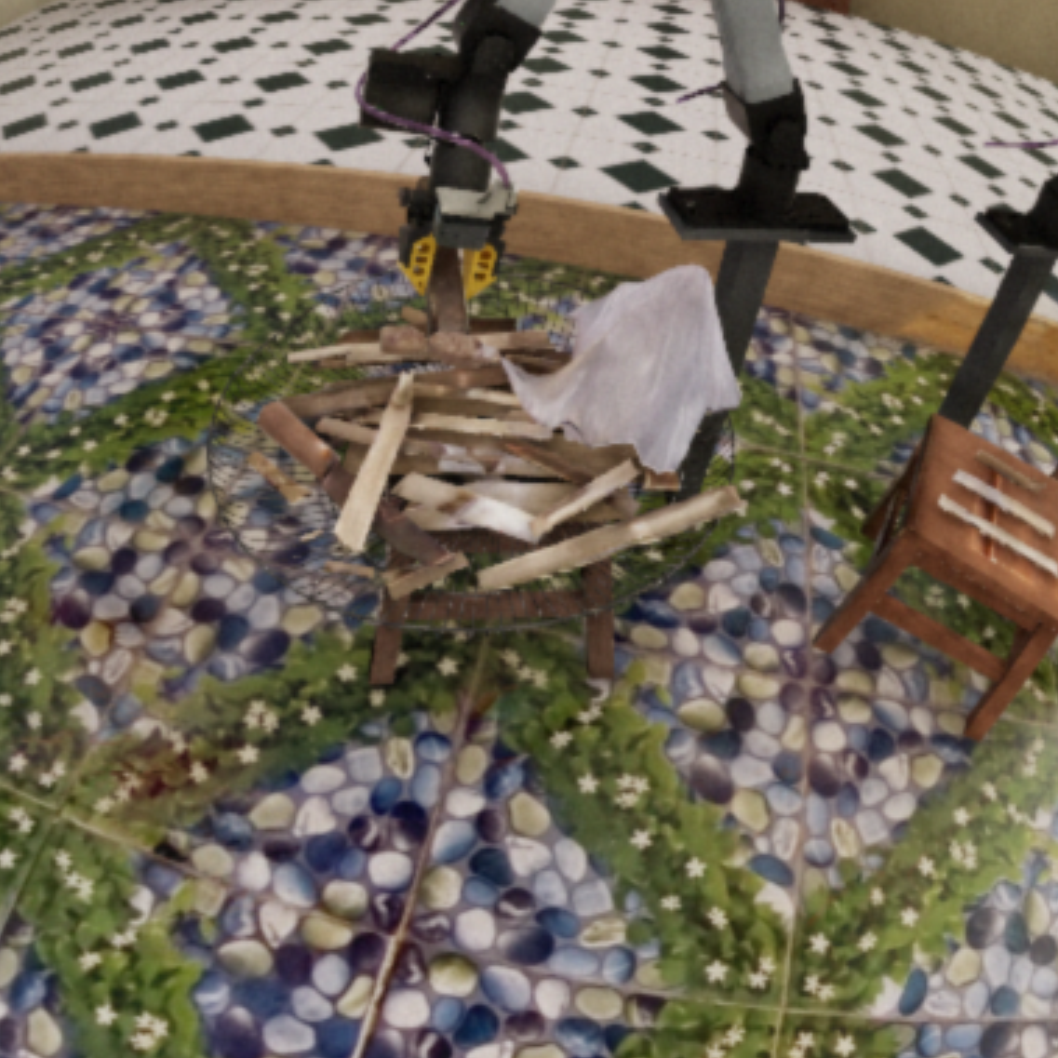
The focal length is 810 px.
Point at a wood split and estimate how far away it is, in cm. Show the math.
Pixel: (545, 559)
Endpoints: (480, 586), (736, 496)
Size in pixels = √((736 - 480)² + (586 - 496)²) = 271 px
Actual size ≈ 23.6 cm
Depth = focal length × actual size / size in pixels = 810 × 23.6 / 271 = 70.5 cm
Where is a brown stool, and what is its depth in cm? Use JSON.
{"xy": [1023, 584], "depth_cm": 72.7}
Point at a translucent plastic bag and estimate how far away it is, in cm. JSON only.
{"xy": [629, 355], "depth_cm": 74.1}
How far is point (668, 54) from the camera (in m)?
2.110
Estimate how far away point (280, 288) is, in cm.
145.4
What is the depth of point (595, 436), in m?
0.728
